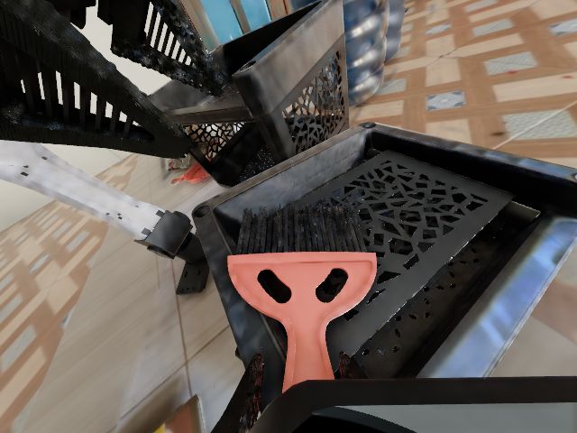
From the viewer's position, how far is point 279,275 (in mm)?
150

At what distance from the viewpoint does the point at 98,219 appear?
2.651 ft

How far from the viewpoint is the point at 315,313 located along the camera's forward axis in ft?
0.416

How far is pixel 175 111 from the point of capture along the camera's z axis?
0.361m

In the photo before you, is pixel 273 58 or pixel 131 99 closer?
pixel 131 99

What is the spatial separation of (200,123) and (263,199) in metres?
0.244

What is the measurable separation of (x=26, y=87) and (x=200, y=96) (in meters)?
0.493

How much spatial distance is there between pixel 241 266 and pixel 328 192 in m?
0.155

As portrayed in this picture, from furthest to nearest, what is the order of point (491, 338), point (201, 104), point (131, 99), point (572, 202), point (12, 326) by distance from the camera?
point (12, 326)
point (201, 104)
point (572, 202)
point (491, 338)
point (131, 99)

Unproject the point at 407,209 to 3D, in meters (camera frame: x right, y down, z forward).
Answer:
(0.141, -0.008, 0.204)

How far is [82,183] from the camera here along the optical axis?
0.247 metres

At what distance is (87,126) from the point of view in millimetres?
78

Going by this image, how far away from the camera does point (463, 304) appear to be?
0.529ft

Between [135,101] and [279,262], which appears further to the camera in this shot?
[279,262]

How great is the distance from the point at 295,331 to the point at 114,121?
0.505 feet

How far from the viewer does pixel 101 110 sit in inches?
2.90

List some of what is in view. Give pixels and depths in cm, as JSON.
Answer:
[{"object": "black patterned panel", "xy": [337, 331], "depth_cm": 13.5}, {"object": "large black crate", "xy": [273, 50], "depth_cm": 21.3}, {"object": "hand brush", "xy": [311, 266], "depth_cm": 15.6}]

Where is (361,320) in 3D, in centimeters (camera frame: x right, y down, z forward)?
(5.9, 8.3, 13.7)
